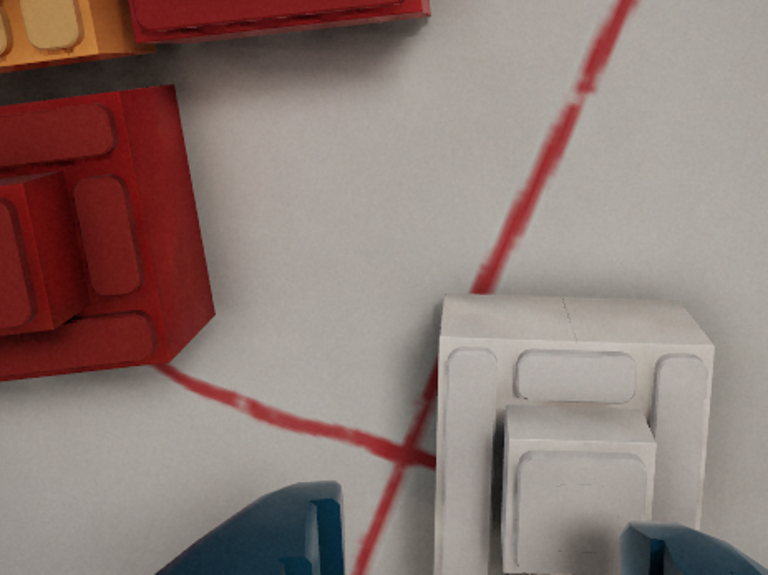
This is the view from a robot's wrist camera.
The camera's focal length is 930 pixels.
Is the pointing axis of your fingers within 1 in of the red block at (102, 191)? (yes/no)
No
